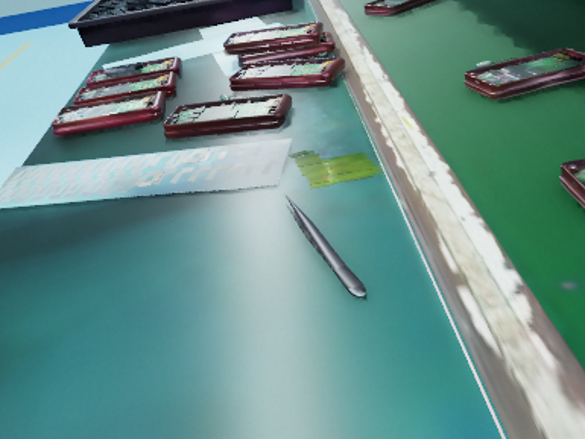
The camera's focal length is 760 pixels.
Q: How far from the camera would you say the black parts tray at x=105, y=12 is, in cm?
A: 117.2 centimetres
Q: I'd like to know which is nearer the camera: the sticker sheet at x=66, y=181 or the grey tweezers at x=360, y=290.
A: The grey tweezers
Q: Along the viewing direction, how far away is the surface at x=249, y=239, in cm?
A: 46.6 centimetres
Q: what is distance between the black parts tray at x=105, y=12 and the sticker sheet at x=66, y=181
Measure in cm.
A: 65.5 centimetres
